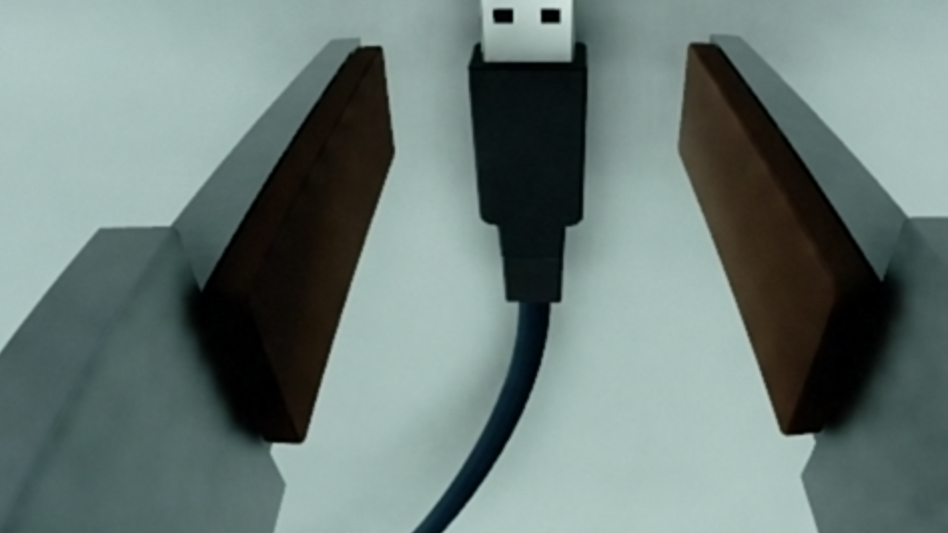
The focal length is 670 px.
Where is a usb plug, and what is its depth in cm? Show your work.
Location: (538, 173)
Edges: (473, 131), (586, 131)
Size in pixels = 586 - 473 = 113 px
True size ≈ 1.5 cm
Depth = focal length · true size / size in pixels = 670 · 1.5 / 113 = 8.9 cm
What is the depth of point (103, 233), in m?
0.03
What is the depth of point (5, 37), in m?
0.09
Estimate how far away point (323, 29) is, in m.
0.09
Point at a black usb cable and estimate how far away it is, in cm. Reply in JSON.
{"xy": [518, 387], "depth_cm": 12.6}
